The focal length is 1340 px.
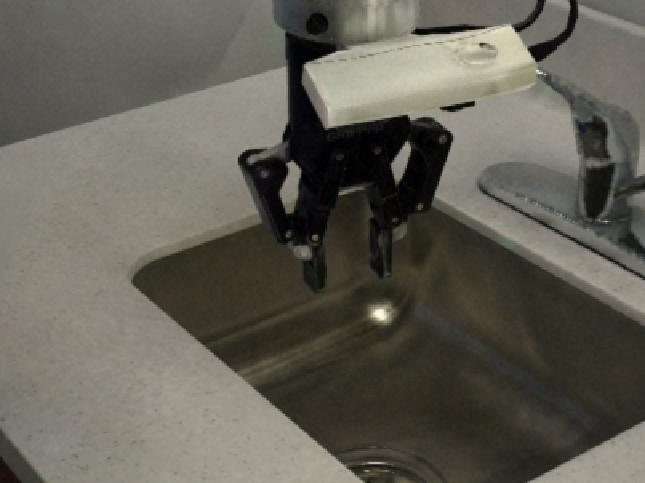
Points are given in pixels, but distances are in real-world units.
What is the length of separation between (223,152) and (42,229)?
192 mm

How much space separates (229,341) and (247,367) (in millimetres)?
27

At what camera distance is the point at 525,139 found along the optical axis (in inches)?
46.83

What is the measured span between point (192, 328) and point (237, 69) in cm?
46.4

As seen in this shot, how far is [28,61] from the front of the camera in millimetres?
1525

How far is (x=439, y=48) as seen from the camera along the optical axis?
743 mm

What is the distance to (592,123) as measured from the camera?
96.9cm

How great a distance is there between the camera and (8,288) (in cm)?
98.8

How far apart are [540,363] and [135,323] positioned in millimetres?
335

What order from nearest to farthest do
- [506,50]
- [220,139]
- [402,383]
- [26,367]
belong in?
[506,50]
[26,367]
[402,383]
[220,139]

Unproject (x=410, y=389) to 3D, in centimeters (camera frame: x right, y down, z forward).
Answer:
(7.4, 12.4, 112.1)

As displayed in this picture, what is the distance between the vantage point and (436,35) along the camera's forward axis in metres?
0.756

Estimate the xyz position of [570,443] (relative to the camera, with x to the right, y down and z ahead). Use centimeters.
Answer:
(19.2, 15.7, 104.0)

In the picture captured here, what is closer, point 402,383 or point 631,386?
point 631,386

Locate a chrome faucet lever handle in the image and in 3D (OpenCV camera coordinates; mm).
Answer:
(613, 152), at (213, -65, 980)

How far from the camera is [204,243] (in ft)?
3.527

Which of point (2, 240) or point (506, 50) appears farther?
point (2, 240)

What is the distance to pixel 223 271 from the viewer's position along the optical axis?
3.603 ft
